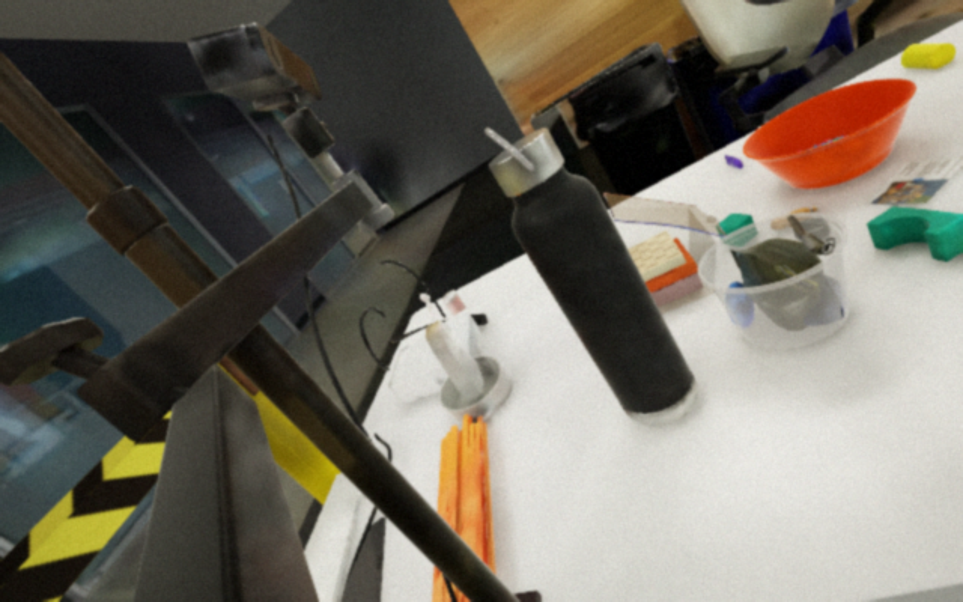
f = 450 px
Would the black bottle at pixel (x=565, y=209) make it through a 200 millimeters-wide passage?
yes
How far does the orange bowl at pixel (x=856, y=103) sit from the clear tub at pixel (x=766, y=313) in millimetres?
421 millimeters
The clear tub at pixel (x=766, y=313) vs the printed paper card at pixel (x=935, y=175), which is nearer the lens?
the clear tub
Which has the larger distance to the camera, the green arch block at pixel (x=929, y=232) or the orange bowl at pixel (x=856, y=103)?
the orange bowl
